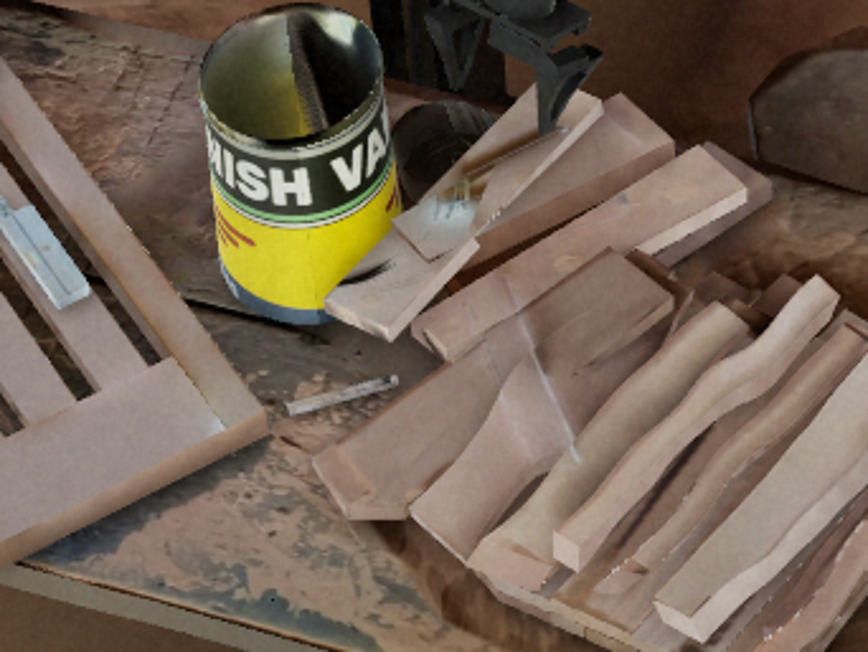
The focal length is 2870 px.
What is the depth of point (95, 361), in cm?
236.2
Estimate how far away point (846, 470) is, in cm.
218.9
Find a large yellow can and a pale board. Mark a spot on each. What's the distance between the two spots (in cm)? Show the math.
Large yellow can: pixel (272, 123), depth ≈ 245.2 cm
Pale board: pixel (389, 277), depth ≈ 234.9 cm
Offset across the image ≈ 17.4 cm
Depth offset = 245.2 - 234.9 = 10.3 cm
Total distance = sqrt(offset across the image^2 + depth offset^2) = sqrt(17.4^2 + 10.3^2) = 20.2 cm
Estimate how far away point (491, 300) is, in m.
2.35
